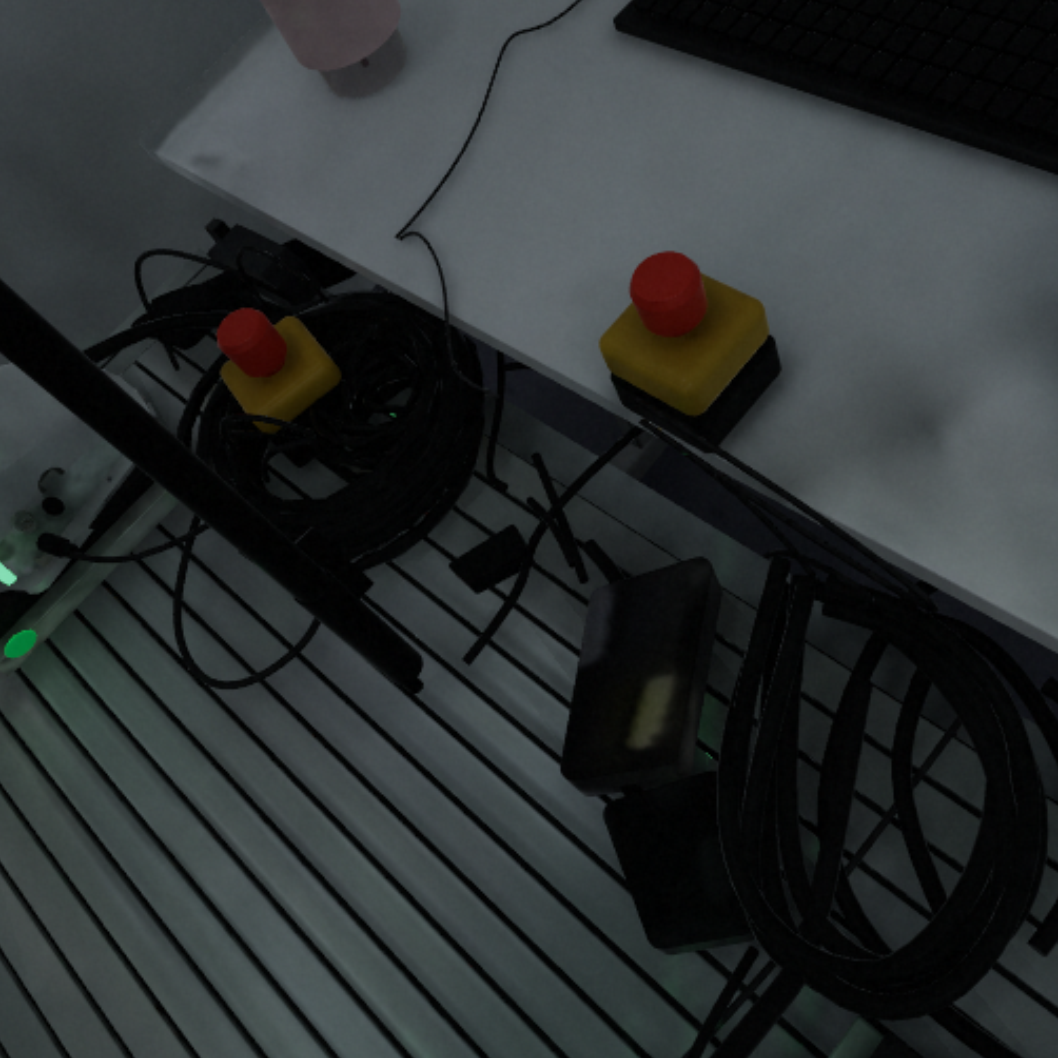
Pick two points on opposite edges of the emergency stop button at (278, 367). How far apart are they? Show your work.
True size: about 8.3 cm
Edges: (227, 357), (343, 380)
Size in the image = sqrt((343 - 227)^2 + (380 - 357)^2) = 118 px
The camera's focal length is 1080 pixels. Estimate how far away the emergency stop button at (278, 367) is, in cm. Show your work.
Distance from the camera = focal length * true size / size in the image = 1080 * 8.3 / 118 = 76.0 cm
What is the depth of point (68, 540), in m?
0.800
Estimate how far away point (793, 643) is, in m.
0.599
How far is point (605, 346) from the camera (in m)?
0.622
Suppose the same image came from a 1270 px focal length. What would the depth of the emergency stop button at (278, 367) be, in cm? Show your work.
Distance from the camera = focal length * true size / size in the image = 1270 * 8.3 / 118 = 89.3 cm
